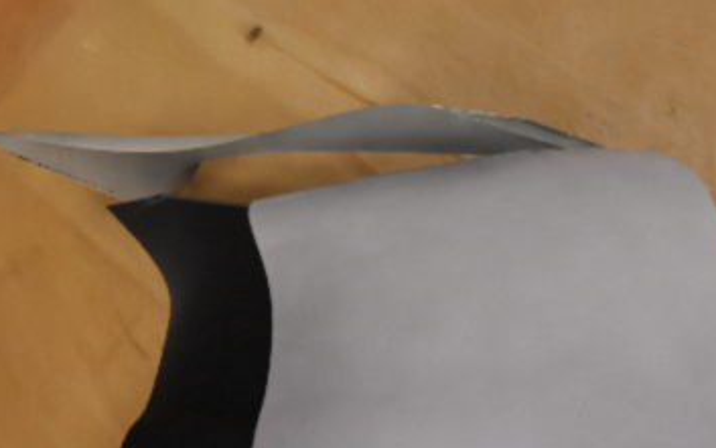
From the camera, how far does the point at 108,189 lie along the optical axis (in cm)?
18.1

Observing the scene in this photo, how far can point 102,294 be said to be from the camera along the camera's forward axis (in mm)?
190

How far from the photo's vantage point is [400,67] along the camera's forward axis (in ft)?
0.608

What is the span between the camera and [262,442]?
9.1 cm

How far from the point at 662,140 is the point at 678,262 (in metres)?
0.088

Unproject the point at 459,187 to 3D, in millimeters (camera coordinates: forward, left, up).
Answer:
(108, -16, 6)

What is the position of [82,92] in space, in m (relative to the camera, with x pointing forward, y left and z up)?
(0.211, 0.085, 0.040)

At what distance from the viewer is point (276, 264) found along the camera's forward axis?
0.115 m

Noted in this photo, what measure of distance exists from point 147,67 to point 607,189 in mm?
156

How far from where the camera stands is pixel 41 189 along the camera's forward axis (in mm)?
205

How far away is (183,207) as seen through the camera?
14.4 centimetres

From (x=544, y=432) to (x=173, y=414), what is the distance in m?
0.058

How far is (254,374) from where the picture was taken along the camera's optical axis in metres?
0.104

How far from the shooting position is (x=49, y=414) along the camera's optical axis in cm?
18.4

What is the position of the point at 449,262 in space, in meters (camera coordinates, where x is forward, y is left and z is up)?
(0.096, -0.012, -0.005)
